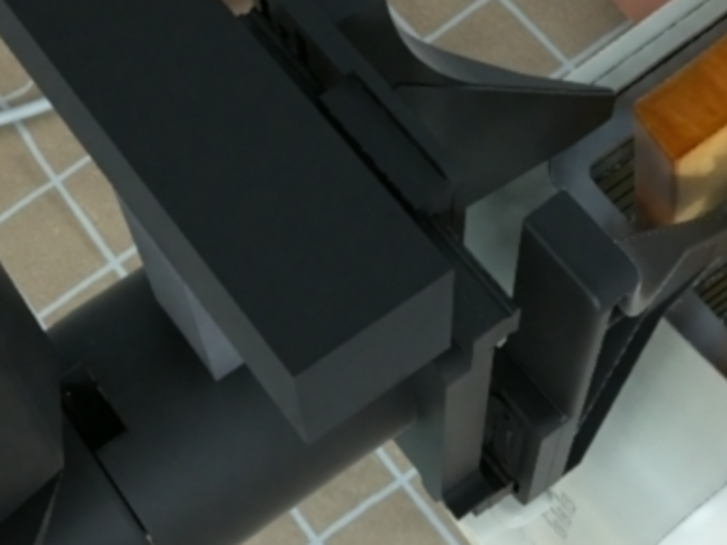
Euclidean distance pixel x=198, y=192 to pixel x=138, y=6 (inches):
1.3
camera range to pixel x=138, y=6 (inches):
7.6
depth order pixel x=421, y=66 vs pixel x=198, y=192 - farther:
pixel x=421, y=66
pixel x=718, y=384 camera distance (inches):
13.1
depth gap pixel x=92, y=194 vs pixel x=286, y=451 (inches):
12.4
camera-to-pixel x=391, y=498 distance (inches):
19.8
